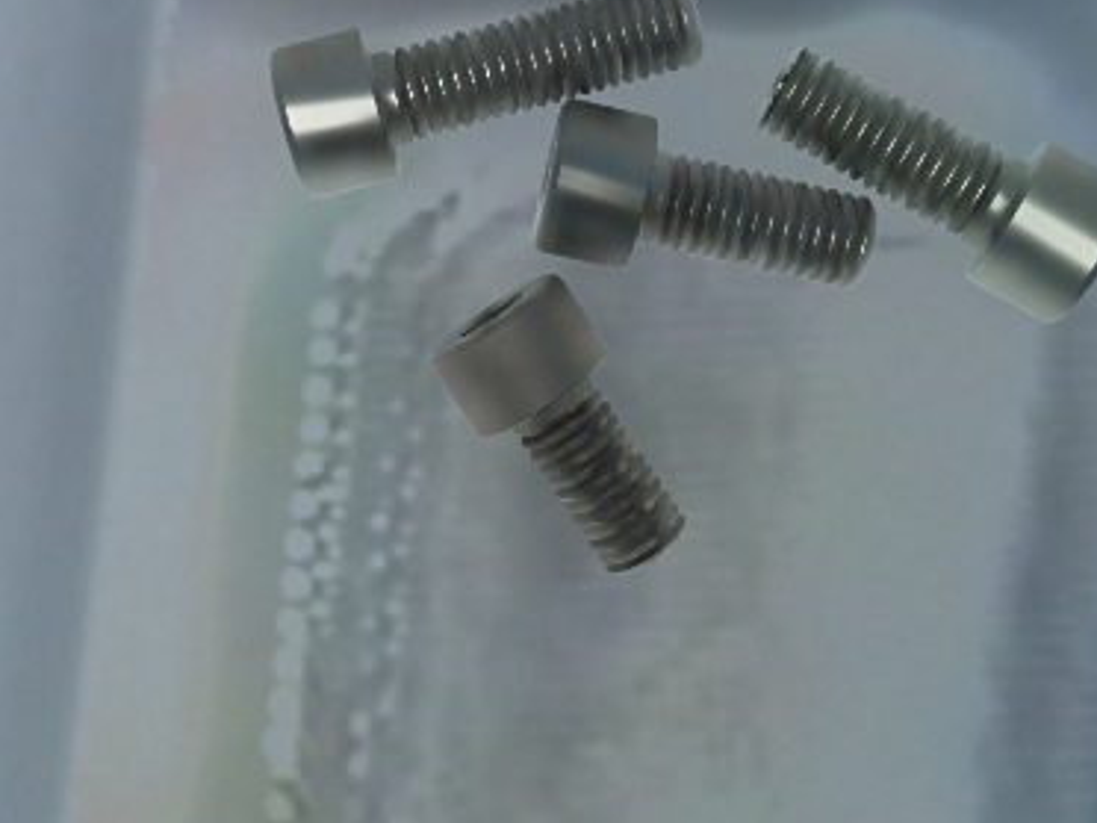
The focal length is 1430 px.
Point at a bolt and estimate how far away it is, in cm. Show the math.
Pixel: (496, 75)
Edge pixels: (283, 127), (698, 16)
Size in pixels = √((698 - 283)² + (127 - 16)²) = 430 px
Physical size ≈ 3.5 cm
Distance from the camera = focal length × physical size / size in pixels = 1430 × 3.5 / 430 = 11.6 cm
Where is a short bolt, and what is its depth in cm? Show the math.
Pixel: (659, 205)
Edge pixels: (545, 172), (872, 247)
Size in pixels = √((872 - 545)² + (247 - 172)²) = 335 px
Physical size ≈ 2.7 cm
Distance from the camera = focal length × physical size / size in pixels = 1430 × 2.7 / 335 = 11.5 cm
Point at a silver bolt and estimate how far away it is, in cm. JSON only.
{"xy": [1015, 243], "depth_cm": 11.0}
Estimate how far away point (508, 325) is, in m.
0.111
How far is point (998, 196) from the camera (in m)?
0.112
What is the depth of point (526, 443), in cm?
11.7
